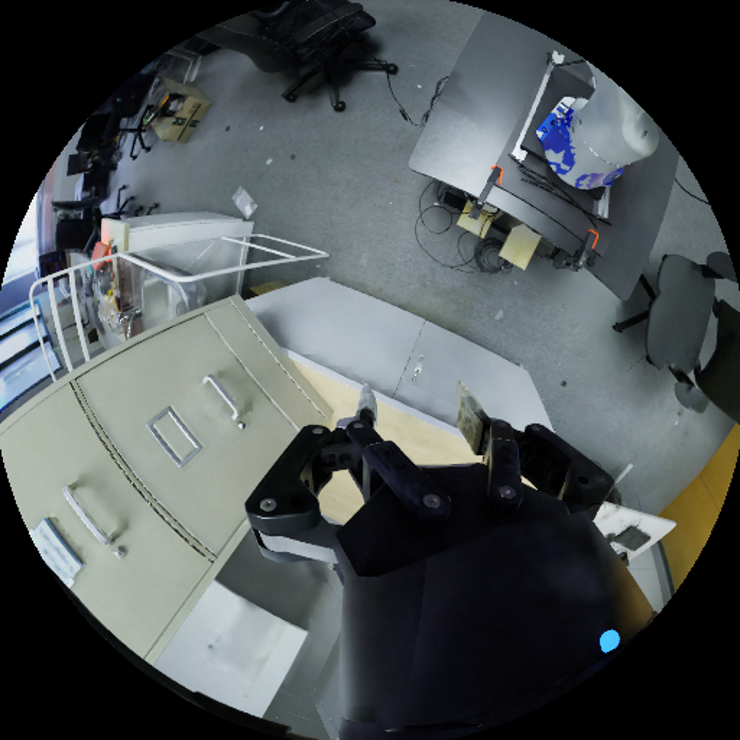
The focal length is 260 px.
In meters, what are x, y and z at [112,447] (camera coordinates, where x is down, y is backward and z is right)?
(0.110, -0.229, -0.369)

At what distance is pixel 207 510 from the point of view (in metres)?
0.306

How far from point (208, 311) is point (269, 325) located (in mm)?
270

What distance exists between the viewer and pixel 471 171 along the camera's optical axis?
1.321ft

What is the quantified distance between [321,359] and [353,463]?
0.588 metres

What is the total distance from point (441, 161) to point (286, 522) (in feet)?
2.038

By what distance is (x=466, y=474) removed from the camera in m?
0.088

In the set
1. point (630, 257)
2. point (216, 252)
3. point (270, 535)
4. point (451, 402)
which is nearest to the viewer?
point (270, 535)

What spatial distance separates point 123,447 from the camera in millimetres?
246

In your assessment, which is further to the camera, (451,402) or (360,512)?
(451,402)

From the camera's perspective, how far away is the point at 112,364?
0.900 ft

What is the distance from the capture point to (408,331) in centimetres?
104.6

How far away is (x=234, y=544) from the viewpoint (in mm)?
305

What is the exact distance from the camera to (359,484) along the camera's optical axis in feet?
0.360

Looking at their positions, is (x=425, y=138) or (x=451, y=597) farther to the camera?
(x=425, y=138)

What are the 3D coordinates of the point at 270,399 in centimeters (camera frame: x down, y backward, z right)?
(6.2, -51.3, -20.6)

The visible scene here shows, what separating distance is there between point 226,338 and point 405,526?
1.761 ft
